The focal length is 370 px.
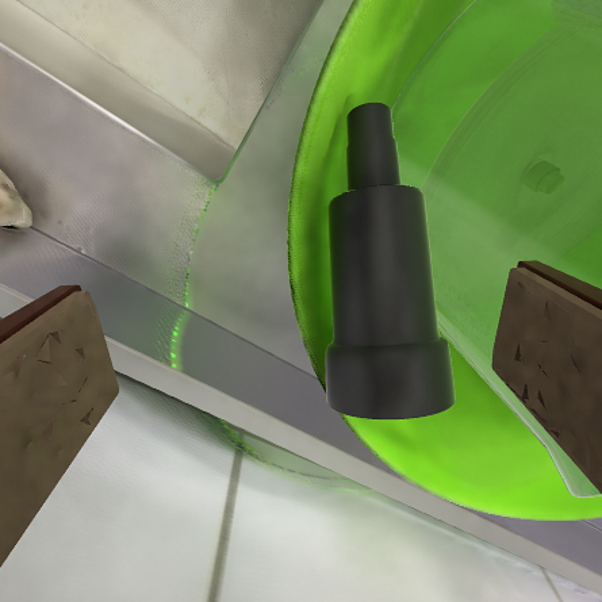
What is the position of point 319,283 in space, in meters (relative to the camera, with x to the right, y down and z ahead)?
(0.009, -0.008, 0.165)

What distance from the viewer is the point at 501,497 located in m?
0.191

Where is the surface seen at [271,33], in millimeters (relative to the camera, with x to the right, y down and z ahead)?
(-33, -307, 424)

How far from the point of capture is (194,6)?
0.413 meters

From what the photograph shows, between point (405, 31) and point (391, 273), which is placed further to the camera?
point (405, 31)

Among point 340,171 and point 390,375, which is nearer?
point 390,375

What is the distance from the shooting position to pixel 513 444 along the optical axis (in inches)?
8.39

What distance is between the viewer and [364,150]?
0.435 feet

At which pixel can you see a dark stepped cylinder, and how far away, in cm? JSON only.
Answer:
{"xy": [397, 310], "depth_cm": 12.2}

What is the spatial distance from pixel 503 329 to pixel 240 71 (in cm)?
47.3

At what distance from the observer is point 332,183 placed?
0.169m

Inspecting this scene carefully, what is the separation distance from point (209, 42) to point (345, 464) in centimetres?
46.5

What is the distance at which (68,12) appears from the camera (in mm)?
411

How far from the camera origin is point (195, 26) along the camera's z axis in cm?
42.0

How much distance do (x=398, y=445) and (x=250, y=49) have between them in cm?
45.3

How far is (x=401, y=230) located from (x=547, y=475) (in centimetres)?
17.8

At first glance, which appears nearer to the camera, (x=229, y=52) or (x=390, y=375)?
(x=390, y=375)

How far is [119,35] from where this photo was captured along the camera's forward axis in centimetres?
42.0
